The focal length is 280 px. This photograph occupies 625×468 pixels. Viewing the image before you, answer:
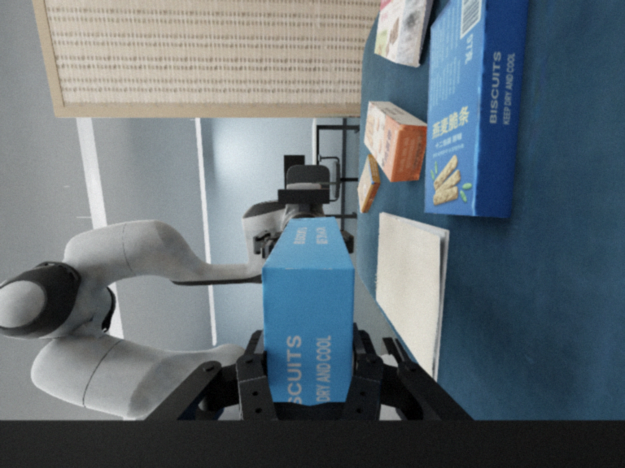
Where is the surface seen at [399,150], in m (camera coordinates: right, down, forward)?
(0.131, -0.125, 0.413)

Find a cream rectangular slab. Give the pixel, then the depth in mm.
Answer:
[420,282], 417 mm

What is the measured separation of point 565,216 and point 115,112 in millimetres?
1135

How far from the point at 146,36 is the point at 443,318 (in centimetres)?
110.2

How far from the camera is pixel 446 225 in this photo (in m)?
0.35

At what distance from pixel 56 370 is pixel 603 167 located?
0.69 meters

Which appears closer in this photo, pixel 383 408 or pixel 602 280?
pixel 602 280

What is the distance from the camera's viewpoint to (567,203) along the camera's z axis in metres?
0.19

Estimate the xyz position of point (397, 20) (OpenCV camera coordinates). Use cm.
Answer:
(12.8, -32.1, 41.4)

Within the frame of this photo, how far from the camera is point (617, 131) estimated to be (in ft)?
0.53

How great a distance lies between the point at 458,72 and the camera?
0.26 meters

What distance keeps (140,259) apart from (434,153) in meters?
0.51

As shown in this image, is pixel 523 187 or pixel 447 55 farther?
pixel 447 55

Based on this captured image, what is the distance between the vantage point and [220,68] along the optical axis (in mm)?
873

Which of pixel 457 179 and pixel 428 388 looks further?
pixel 457 179

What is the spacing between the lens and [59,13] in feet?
2.70

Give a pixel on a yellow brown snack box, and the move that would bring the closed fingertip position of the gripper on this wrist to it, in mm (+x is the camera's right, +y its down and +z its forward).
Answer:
[366, 186], offset (139, -191, 517)

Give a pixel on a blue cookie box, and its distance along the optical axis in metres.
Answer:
[471,102], 0.239 metres

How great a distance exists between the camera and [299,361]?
0.500ft

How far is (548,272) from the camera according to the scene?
207 millimetres
